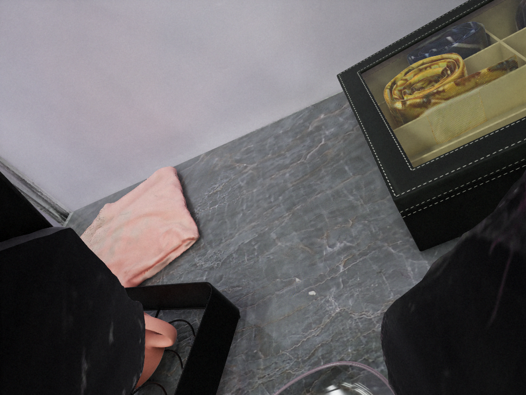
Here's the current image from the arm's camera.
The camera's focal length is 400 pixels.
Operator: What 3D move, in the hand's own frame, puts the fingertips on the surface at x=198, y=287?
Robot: 0.067 metres to the left, 0.116 metres down, 0.307 metres forward
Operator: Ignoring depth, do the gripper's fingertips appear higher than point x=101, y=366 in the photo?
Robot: Yes
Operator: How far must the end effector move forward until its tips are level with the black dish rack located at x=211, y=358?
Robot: 0.257 metres
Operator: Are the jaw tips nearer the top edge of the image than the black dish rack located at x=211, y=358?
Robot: Yes
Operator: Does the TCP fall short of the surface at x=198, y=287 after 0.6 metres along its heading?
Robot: No
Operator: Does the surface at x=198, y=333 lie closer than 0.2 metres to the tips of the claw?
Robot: No
